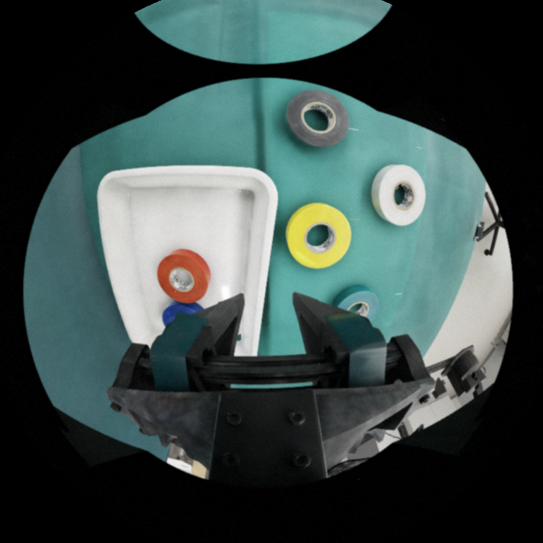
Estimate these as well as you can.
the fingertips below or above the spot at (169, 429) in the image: above
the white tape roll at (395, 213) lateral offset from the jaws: right: 15.5 cm
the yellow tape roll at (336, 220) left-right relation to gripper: right
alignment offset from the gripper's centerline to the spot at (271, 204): right: 0.4 cm, up: 6.9 cm
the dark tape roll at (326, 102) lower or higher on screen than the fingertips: higher
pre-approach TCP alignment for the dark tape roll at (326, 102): right: 6.1 cm, up: 18.3 cm
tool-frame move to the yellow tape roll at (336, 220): right: 7.7 cm, up: 5.1 cm, forward: 7.5 cm
